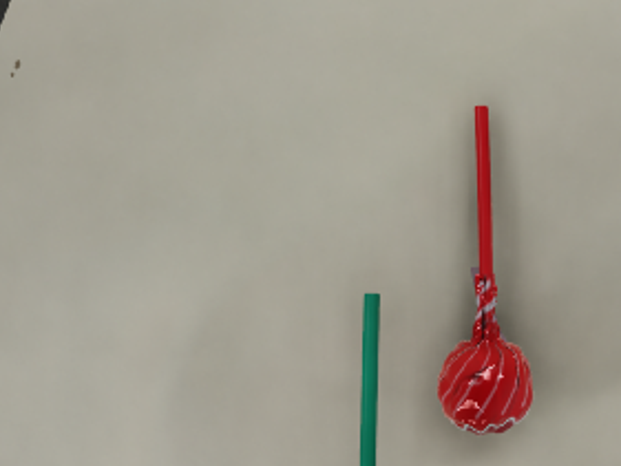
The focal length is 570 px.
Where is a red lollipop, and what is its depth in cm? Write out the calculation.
Position in the image: (489, 378)
Opposite edges: (485, 106), (485, 434)
Apparent size = 434 - 106 = 328 px
Actual size ≈ 8.7 cm
Distance = focal length · actual size / apparent size = 570 · 8.7 / 328 = 15.1 cm
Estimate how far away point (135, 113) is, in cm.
15.3
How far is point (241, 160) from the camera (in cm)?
15.5
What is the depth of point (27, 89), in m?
0.151
